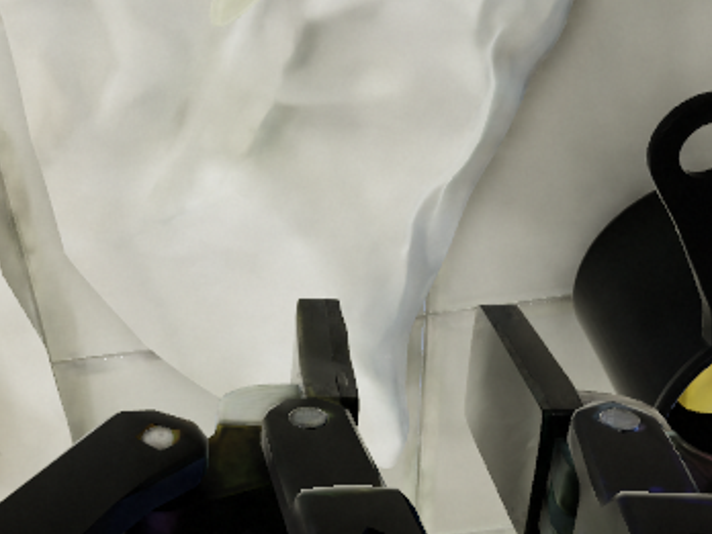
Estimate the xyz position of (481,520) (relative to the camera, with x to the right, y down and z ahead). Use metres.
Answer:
(0.045, 0.091, 0.370)

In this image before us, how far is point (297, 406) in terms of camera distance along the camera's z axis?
0.127 m

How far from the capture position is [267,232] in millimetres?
252

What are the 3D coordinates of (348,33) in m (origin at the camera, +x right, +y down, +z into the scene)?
(-0.002, -0.052, 0.225)

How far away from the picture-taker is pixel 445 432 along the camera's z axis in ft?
1.100

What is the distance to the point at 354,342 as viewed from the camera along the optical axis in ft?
0.886

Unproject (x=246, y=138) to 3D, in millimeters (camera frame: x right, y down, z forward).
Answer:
(-26, -30, 235)

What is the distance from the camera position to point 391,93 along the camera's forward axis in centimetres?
23.2

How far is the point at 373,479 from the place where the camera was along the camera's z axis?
0.113 m

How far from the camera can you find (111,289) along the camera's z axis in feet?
0.864

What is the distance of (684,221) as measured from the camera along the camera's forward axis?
8.49 inches

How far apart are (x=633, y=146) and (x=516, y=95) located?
0.046 meters

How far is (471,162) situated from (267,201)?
51mm

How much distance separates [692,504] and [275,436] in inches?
1.81

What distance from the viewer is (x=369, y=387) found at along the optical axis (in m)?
0.275

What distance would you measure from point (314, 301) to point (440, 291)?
0.135m
